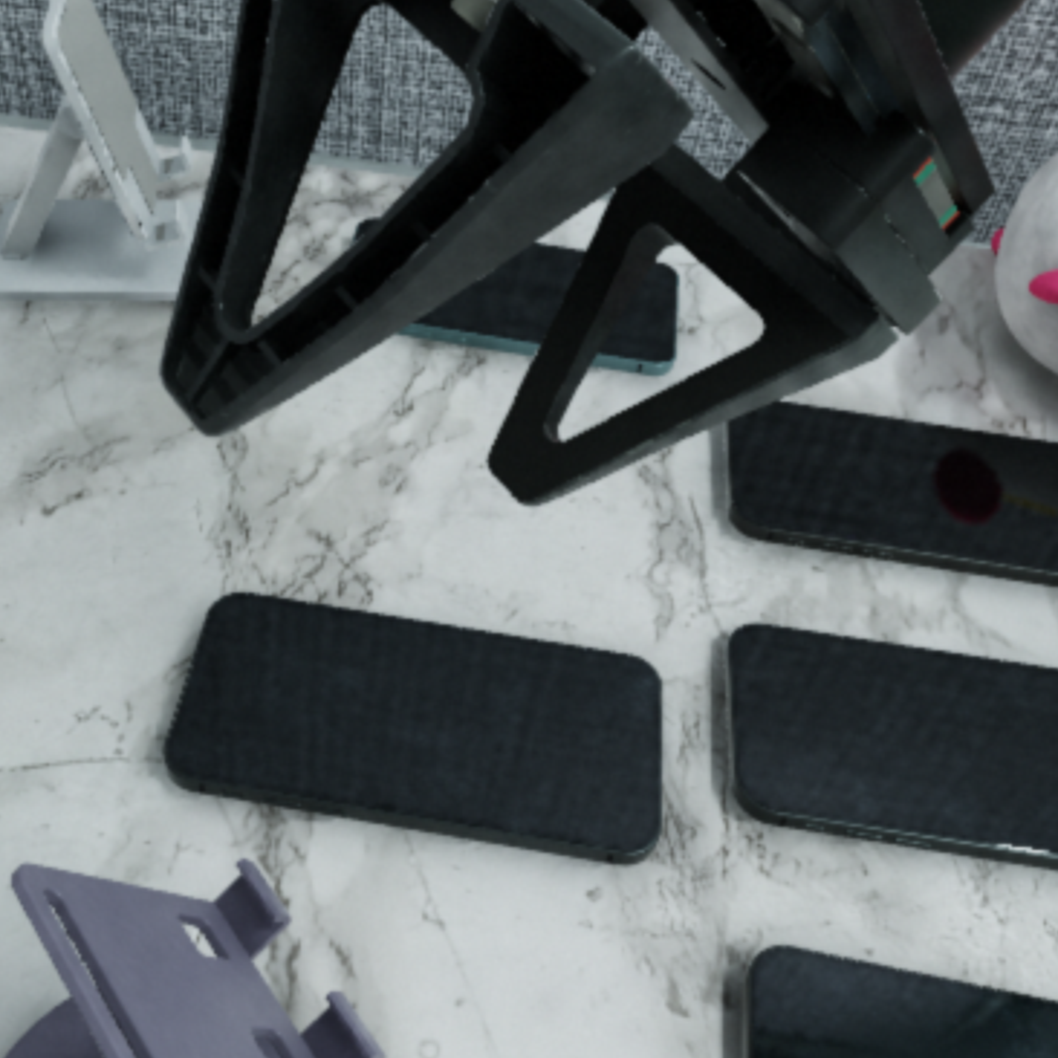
**Question:** Measure longest side of the black phone at x=469, y=692. Report lengths in inches.
**Answer:** I'd put the black phone at x=469, y=692 at 5.7 in.

**Question:** Which sits further from the lens, the black phone at x=469, y=692 or the white phone stand at x=122, y=261?
**Answer:** The white phone stand is the farther one.

**Question:** How far do you reckon the black phone at x=469, y=692 is from the white phone stand at x=122, y=261 in inches?
**Answer:** Around 10.0 in, point to point.

